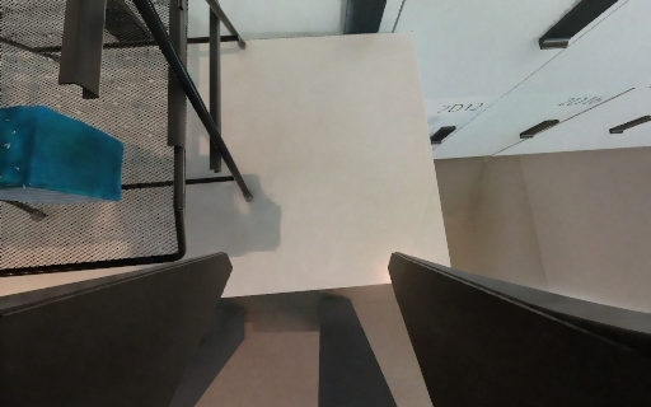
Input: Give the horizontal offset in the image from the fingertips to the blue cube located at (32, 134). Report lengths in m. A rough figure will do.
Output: left by 0.18 m
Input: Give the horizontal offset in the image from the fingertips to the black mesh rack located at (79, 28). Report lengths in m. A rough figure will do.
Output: left by 0.11 m
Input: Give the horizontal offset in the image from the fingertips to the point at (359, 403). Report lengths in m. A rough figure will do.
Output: right by 0.07 m
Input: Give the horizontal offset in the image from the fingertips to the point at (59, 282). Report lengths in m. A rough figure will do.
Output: left by 0.35 m
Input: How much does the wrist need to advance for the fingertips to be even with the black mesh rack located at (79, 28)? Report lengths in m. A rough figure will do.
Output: 0.07 m
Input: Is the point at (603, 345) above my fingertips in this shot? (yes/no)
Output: no
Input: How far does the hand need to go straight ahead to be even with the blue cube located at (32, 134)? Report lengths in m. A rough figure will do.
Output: 0.07 m
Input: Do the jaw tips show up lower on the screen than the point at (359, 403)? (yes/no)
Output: no
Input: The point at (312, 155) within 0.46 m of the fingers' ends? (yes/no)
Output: yes
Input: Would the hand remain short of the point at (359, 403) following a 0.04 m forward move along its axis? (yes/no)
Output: no
